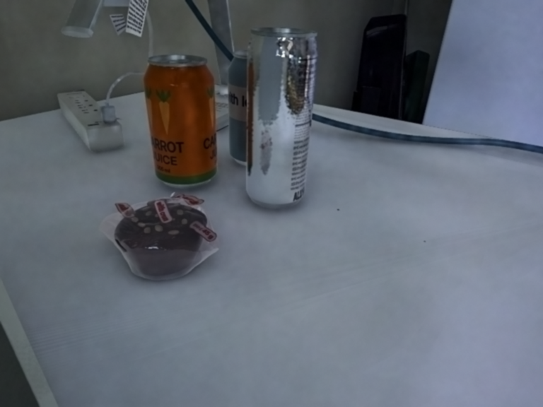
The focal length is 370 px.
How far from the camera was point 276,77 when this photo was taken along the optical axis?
0.940 feet

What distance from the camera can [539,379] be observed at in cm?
20.0

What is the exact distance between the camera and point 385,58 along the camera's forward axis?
1646mm

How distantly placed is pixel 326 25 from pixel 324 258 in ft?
4.139

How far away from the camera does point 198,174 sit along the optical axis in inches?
14.48

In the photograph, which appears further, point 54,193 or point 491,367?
point 54,193

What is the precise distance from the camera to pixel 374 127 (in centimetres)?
58.7

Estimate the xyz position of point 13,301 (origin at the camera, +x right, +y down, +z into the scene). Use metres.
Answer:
(-0.165, 0.062, 0.234)

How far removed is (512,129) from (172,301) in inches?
44.03

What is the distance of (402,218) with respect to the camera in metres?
0.343

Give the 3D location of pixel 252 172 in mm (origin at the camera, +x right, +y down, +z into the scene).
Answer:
(-17, -28, 338)

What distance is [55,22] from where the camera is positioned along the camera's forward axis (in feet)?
1.876

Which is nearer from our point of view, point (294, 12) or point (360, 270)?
point (360, 270)

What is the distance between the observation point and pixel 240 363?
0.201 m

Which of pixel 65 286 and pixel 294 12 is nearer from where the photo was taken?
pixel 65 286

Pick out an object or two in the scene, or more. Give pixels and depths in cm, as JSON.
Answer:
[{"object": "orange soda can", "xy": [192, 90], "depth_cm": 32.7}, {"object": "white power strip", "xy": [97, 116], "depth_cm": 48.0}, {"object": "white folding desk lamp", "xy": [78, 24], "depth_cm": 35.4}, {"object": "dark teal cable", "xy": [377, 132], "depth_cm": 52.9}, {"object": "silver can", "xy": [275, 114], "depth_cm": 30.1}]

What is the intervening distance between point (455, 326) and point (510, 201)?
21.7 centimetres

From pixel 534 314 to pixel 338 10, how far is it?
1.391m
